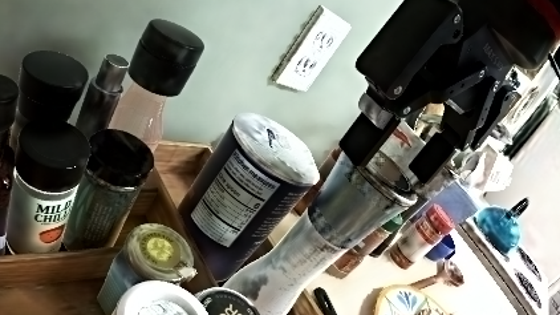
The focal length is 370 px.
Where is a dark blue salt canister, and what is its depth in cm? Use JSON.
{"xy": [251, 197], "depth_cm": 27.6}
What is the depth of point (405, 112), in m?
0.176
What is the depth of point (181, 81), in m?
0.274
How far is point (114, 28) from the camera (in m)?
0.301
